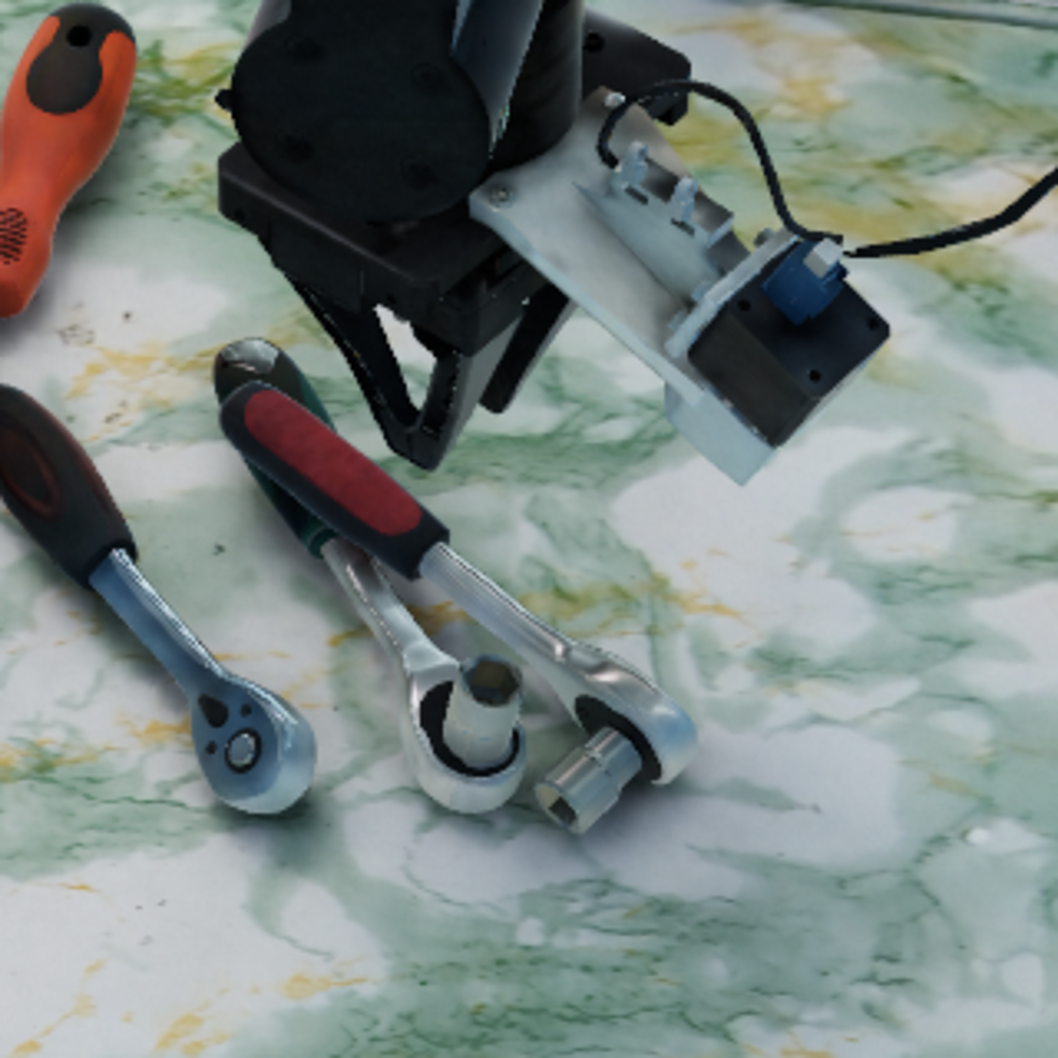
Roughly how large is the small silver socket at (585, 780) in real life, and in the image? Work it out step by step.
True span ~ 2.7 cm
Edges: (550, 816), (627, 739)
Apparent span = sqrt((627 - 550)**2 + (816 - 739)**2) = 109 px
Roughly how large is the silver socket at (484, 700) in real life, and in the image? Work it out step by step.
True span ~ 2.8 cm
Edges: (468, 759), (498, 654)
Apparent span = sqrt((498 - 468)**2 + (759 - 654)**2) = 109 px
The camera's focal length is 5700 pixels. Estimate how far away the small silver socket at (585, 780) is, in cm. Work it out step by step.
Depth = focal length * true span / apparent span = 5700 * 2.7 / 109 = 141.2 cm
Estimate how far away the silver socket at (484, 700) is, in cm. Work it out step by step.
Depth = focal length * true span / apparent span = 5700 * 2.8 / 109 = 146.4 cm
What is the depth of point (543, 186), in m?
1.294
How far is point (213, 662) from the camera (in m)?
1.402
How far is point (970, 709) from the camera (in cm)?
143.9
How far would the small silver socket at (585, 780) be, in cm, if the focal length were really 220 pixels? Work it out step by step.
Depth = focal length * true span / apparent span = 220 * 2.7 / 109 = 5.4 cm
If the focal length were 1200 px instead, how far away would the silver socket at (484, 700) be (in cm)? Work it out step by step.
Depth = focal length * true span / apparent span = 1200 * 2.8 / 109 = 30.8 cm
